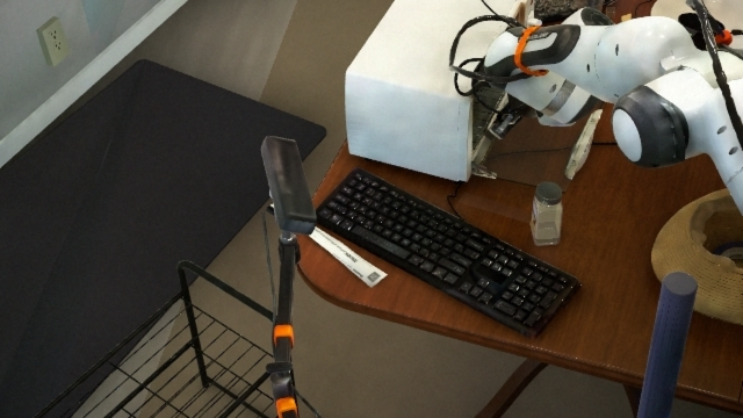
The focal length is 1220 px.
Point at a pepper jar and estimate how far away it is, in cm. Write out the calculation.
Position in the image: (548, 216)
Edge pixels: (530, 220), (561, 224)
Span in the image = √((561 - 530)² + (224 - 220)²) = 31 px
Actual span ≈ 5.5 cm
Distance from the camera = focal length × actual span / span in the image = 1220 × 5.5 / 31 = 216.5 cm
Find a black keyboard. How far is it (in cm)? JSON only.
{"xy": [464, 259], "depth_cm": 199.4}
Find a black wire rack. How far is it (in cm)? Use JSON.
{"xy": [189, 265], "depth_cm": 250.0}
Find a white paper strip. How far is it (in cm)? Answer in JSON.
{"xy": [365, 268], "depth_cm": 200.6}
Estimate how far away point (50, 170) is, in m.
3.363
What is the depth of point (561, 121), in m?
1.886
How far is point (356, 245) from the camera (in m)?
2.051
